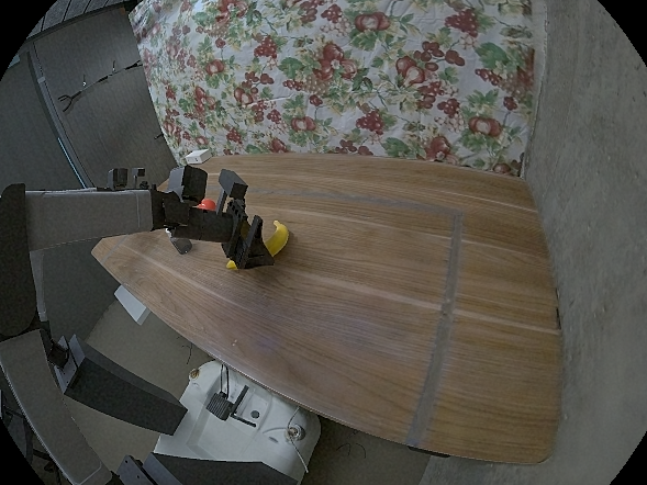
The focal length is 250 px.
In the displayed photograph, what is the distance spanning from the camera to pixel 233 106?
2.835ft

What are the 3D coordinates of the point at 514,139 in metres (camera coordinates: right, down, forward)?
(0.557, -0.306, 0.551)

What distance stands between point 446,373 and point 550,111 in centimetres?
66.5

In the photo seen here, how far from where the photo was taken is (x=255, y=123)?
0.90 m

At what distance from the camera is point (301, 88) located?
72.5 centimetres

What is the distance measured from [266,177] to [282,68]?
14.90 inches

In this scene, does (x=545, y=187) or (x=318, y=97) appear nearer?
(x=545, y=187)

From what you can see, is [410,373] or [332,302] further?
[332,302]

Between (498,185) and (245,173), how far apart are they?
2.739 ft

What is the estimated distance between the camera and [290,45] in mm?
619

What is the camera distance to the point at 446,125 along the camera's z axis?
0.63 metres

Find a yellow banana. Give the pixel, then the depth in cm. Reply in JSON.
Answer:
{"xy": [279, 238], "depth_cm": 52.7}

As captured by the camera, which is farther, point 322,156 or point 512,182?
point 322,156

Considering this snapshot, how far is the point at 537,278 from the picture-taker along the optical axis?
361mm

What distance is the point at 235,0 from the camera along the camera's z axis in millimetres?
523

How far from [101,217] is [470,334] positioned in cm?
52.3

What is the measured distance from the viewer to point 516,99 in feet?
1.54

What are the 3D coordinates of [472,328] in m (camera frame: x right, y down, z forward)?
(0.234, 0.134, 0.334)
